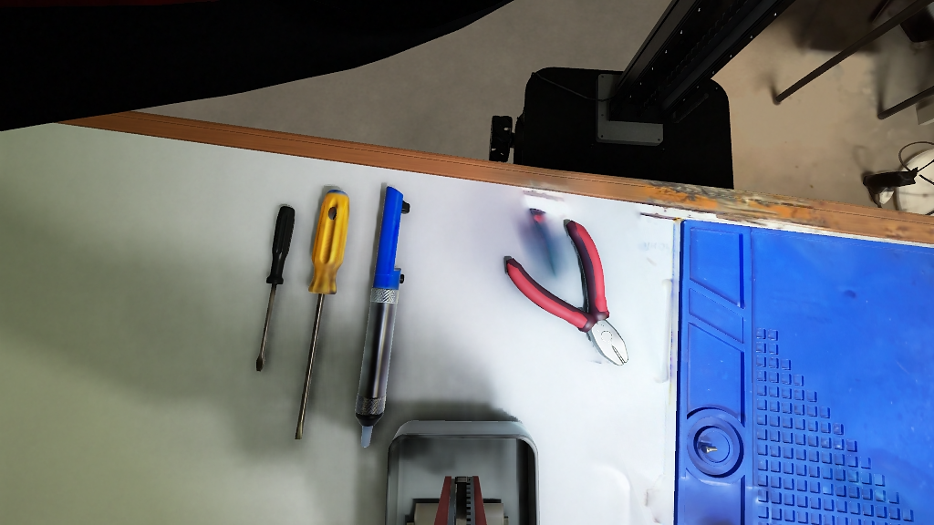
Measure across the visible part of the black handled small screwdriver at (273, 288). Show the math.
Real size ~ 12.1 cm
Endpoints: (260, 371), (287, 206)
Size in the image = sqrt((287 - 260)**2 + (371 - 206)**2) = 167 px
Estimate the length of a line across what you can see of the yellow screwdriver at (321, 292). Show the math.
Real size ~ 17.4 cm
Endpoints: (300, 439), (337, 189)
Size in the image = sqrt((337 - 300)**2 + (439 - 189)**2) = 253 px
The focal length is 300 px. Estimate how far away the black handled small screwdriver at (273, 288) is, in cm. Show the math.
Distance = focal length * real size / size in the image = 300 * 12.1 / 167 = 21.7 cm
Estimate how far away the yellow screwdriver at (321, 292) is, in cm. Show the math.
Distance = focal length * real size / size in the image = 300 * 17.4 / 253 = 20.6 cm
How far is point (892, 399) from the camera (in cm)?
21.3
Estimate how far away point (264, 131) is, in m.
0.24
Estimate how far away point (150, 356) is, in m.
0.22
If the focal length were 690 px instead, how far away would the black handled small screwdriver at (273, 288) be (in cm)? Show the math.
Distance = focal length * real size / size in the image = 690 * 12.1 / 167 = 50.0 cm
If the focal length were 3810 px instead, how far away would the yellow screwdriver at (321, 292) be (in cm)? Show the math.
Distance = focal length * real size / size in the image = 3810 * 17.4 / 253 = 262.0 cm
